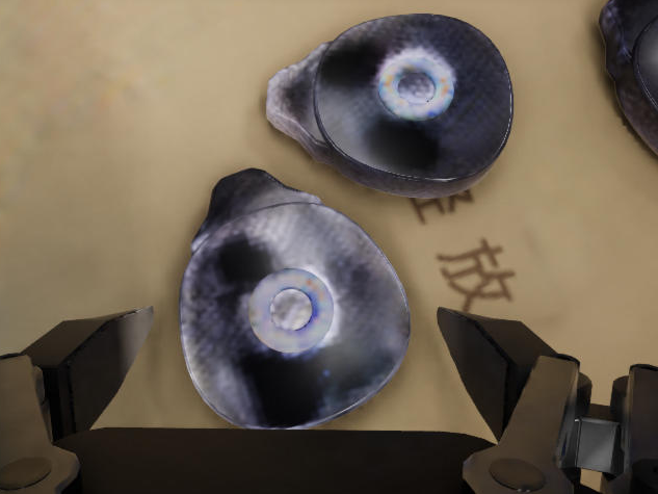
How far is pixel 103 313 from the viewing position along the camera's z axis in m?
0.17

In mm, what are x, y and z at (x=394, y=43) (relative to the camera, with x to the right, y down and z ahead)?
(23, -73, 191)

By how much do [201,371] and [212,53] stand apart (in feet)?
0.41

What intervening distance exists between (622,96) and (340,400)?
0.15 meters

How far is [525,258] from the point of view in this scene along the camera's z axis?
0.606 feet

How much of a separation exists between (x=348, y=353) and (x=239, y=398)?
0.113ft

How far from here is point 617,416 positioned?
9.2cm

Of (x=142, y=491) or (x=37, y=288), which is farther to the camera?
(x=37, y=288)

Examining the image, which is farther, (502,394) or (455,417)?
(455,417)

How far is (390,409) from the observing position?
168 millimetres

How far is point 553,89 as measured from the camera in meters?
0.21

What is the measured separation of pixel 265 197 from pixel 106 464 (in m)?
0.12

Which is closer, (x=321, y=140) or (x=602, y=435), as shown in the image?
(x=602, y=435)

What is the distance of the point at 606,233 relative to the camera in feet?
0.62

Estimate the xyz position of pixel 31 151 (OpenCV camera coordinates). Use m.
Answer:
(-0.110, -0.035, 0.191)

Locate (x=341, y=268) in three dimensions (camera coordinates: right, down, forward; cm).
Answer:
(0.4, 0.7, 16.4)

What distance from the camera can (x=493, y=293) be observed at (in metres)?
0.18

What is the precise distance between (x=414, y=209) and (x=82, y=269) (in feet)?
0.38

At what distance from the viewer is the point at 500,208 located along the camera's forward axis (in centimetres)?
19.0

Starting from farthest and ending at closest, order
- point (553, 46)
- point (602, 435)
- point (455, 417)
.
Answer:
point (553, 46) → point (455, 417) → point (602, 435)

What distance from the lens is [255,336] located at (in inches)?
6.18

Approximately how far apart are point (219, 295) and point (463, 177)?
87 mm

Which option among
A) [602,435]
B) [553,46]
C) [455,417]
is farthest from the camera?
[553,46]
